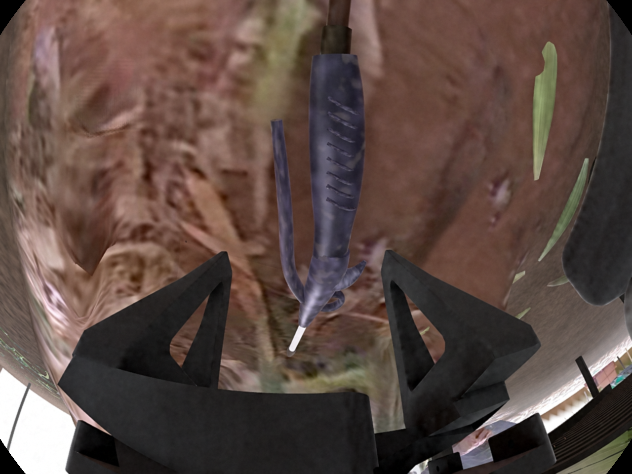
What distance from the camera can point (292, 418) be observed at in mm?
36

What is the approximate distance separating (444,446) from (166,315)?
103 millimetres

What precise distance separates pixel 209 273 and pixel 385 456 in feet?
0.298

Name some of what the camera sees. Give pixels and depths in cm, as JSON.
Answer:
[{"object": "narrow green strip", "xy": [564, 218], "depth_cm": 17.0}, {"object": "air blow gun", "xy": [340, 176], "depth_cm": 12.6}]

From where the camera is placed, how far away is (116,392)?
0.114 ft

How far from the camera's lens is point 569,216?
168mm

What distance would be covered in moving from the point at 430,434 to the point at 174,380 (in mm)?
82

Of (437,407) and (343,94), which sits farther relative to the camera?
(343,94)

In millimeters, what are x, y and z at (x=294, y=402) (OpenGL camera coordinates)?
(-4, -28, -38)

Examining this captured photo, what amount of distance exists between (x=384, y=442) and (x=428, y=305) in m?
0.049

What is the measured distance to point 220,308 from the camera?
4.03 inches

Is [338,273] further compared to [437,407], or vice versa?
[338,273]

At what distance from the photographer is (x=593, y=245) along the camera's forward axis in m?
0.107

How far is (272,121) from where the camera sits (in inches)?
4.51

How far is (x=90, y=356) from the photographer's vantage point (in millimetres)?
38

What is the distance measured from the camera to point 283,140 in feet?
0.399

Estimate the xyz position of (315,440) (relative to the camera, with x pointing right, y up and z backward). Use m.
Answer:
(0.000, -0.033, -0.032)

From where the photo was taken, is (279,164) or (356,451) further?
(279,164)
